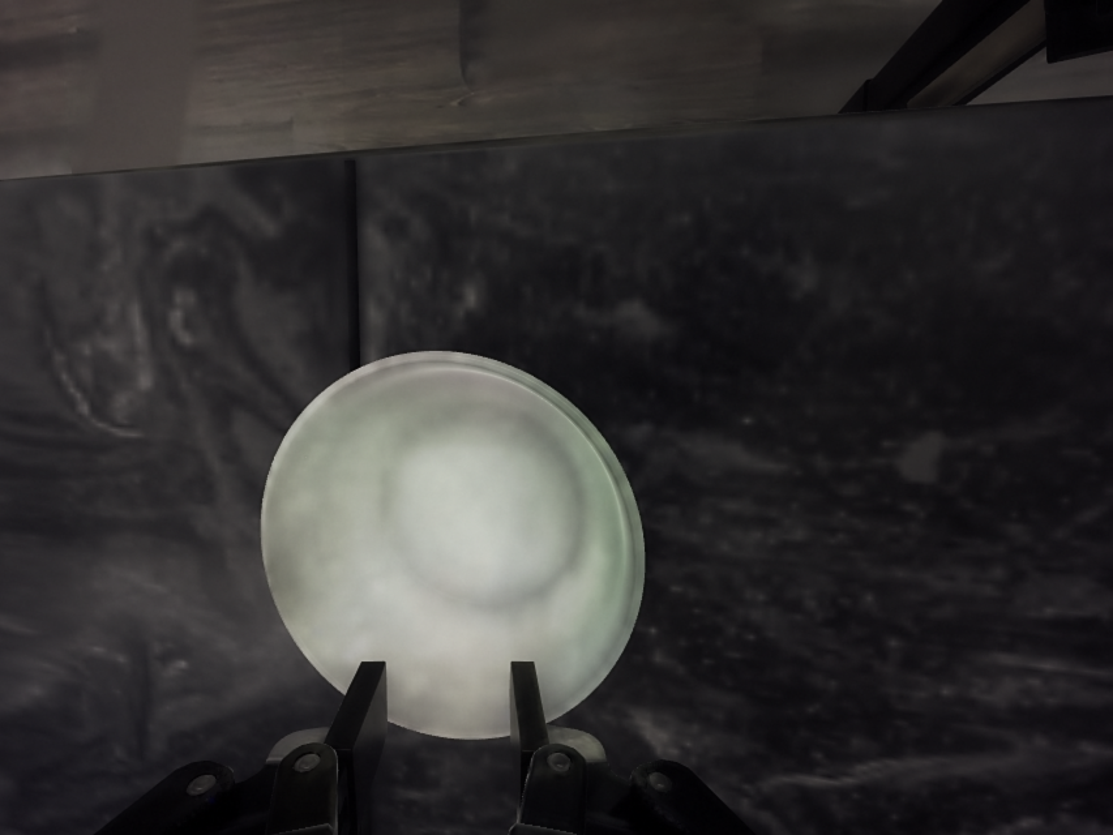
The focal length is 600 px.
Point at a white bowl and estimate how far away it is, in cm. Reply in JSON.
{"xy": [442, 471], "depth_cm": 21.9}
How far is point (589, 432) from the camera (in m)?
0.155
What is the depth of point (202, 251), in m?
0.233
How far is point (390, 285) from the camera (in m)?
0.216
